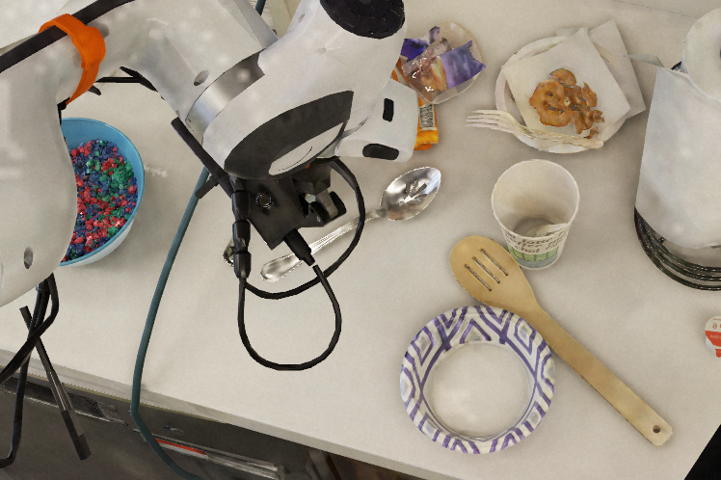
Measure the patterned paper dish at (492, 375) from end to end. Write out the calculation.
Actual span ≈ 15.2 cm
Endpoints: (400, 379), (554, 379)
Span in pixels = 554 - 400 = 154 px
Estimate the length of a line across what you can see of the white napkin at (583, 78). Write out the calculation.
Actual span ≈ 13.8 cm
Endpoints: (517, 105), (630, 60)
Span in pixels = √((630 - 517)² + (105 - 60)²) = 122 px
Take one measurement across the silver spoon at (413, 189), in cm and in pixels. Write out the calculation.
Actual span ≈ 7.5 cm
Endpoints: (386, 217), (435, 168)
Span in pixels = √((435 - 386)² + (217 - 168)²) = 69 px
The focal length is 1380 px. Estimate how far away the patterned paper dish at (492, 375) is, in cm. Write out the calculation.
Depth = focal length × actual span / span in pixels = 1380 × 15.2 / 154 = 136.2 cm
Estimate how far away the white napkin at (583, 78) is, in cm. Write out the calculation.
Depth = focal length × actual span / span in pixels = 1380 × 13.8 / 122 = 156.1 cm
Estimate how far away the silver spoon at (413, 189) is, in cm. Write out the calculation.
Depth = focal length × actual span / span in pixels = 1380 × 7.5 / 69 = 150.0 cm
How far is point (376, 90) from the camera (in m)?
1.071
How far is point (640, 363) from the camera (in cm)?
139.7
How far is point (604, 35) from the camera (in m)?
1.581
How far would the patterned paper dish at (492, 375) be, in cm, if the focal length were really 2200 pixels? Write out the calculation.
Depth = focal length × actual span / span in pixels = 2200 × 15.2 / 154 = 217.1 cm
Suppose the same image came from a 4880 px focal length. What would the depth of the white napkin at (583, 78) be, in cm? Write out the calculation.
Depth = focal length × actual span / span in pixels = 4880 × 13.8 / 122 = 552.0 cm
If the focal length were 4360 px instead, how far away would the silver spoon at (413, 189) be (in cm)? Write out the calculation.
Depth = focal length × actual span / span in pixels = 4360 × 7.5 / 69 = 473.9 cm
